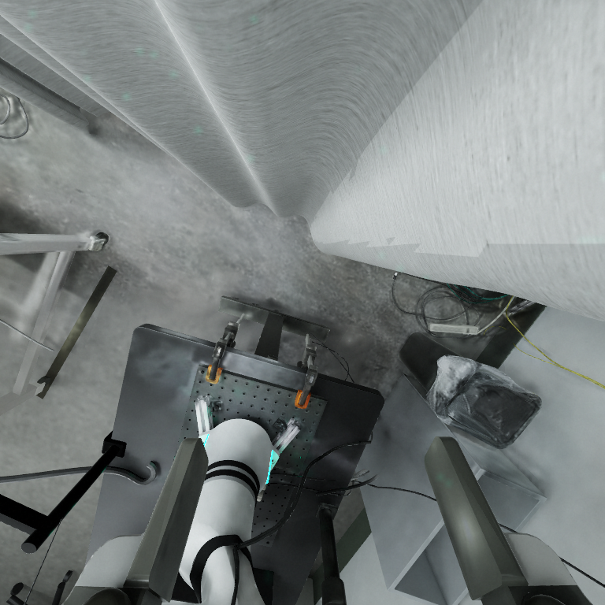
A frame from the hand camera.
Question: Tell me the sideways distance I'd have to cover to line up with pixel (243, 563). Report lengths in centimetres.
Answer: 8.5 centimeters left

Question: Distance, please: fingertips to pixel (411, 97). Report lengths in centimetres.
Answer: 24.1 centimeters

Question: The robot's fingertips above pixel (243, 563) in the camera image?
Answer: yes

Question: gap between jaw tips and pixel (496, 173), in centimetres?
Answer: 15.9 centimeters

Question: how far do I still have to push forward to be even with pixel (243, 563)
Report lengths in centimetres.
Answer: 3.2 centimeters

